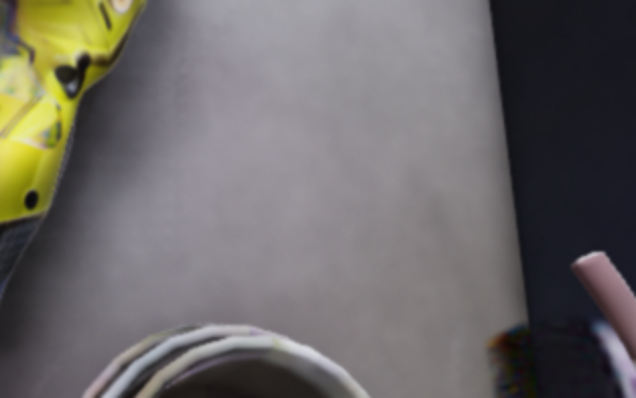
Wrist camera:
what depth is the surface at (545, 159) at
=> The depth of the surface at (545, 159) is 309 millimeters.
what depth is the surface at (620, 362) at
=> The depth of the surface at (620, 362) is 272 millimeters.
what depth is the surface at (252, 382) at
=> The depth of the surface at (252, 382) is 178 millimeters.
what depth is the curved cable at (596, 273) at
=> The depth of the curved cable at (596, 273) is 225 millimeters.
